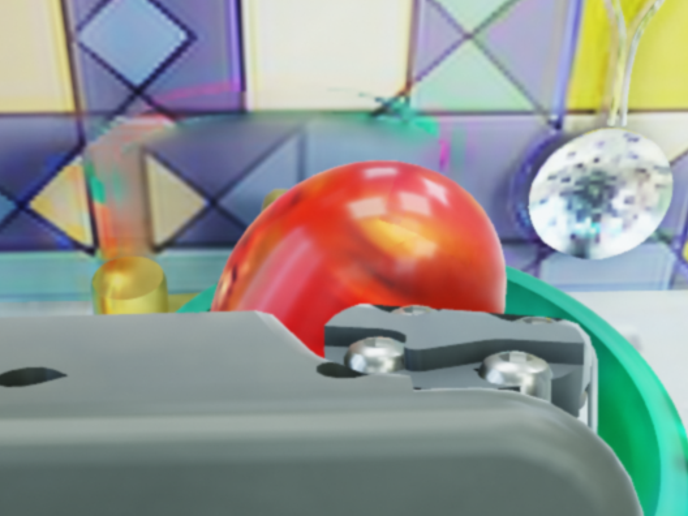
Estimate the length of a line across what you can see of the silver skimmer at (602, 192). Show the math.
True span ≈ 4.6 cm
Edges: (534, 227), (666, 161)
Span in pixels = √((666 − 534)² + (227 − 161)²) = 148 px
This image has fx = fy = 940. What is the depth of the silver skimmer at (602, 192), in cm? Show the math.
Distance = focal length × true span / span in pixels = 940 × 4.6 / 148 = 29.2 cm
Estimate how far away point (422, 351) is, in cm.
6.6
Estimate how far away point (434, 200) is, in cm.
12.7
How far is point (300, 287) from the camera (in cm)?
12.7
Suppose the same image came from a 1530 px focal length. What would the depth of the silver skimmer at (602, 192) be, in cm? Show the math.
Distance = focal length × true span / span in pixels = 1530 × 4.6 / 148 = 47.6 cm
